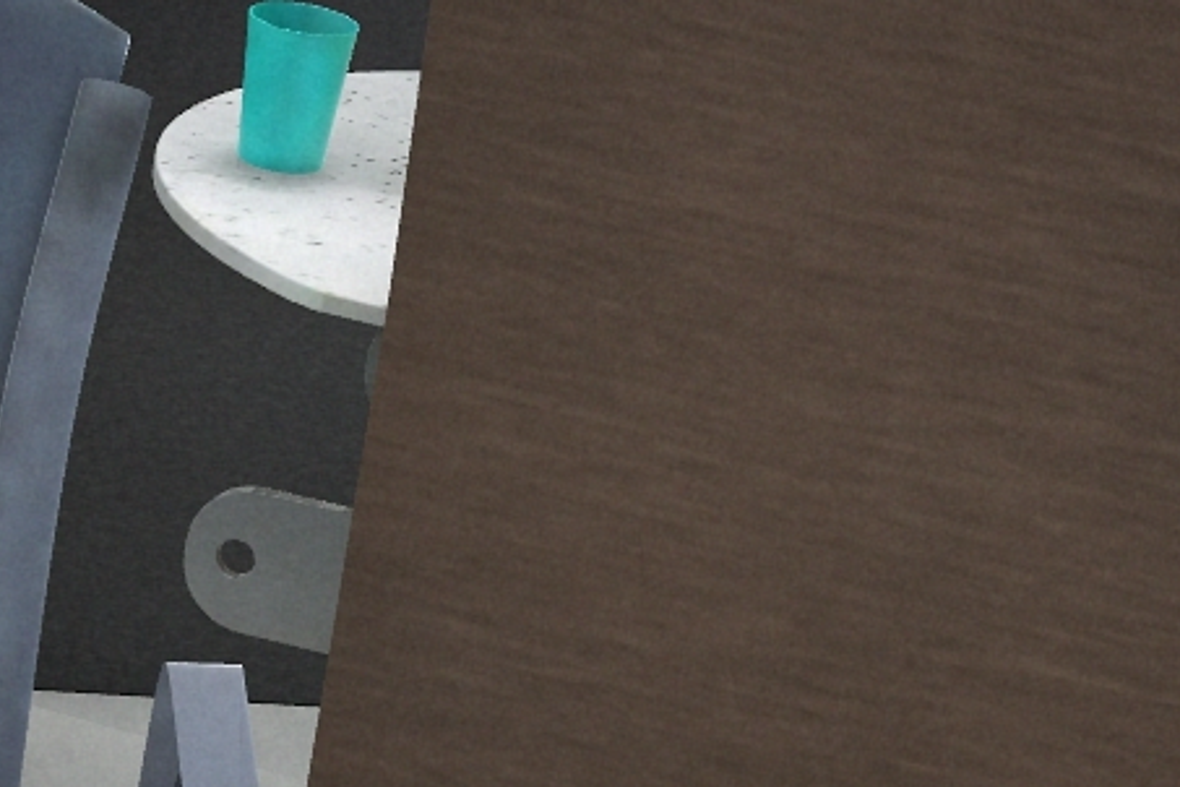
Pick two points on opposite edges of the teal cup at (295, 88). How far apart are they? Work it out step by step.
Physical span ~ 4.2 cm
Opposite edges: (245, 76), (338, 99)
Span in pixels = sqrt((338 - 245)**2 + (99 - 76)**2) = 96 px
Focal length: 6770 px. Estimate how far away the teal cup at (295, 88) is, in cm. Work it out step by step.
Distance = focal length * physical span / span in pixels = 6770 * 4.2 / 96 = 296.2 cm
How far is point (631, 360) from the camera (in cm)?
279.5
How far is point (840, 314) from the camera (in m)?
2.769
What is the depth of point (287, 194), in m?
2.941
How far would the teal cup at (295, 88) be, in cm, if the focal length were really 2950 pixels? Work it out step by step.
Distance = focal length * physical span / span in pixels = 2950 * 4.2 / 96 = 129.1 cm
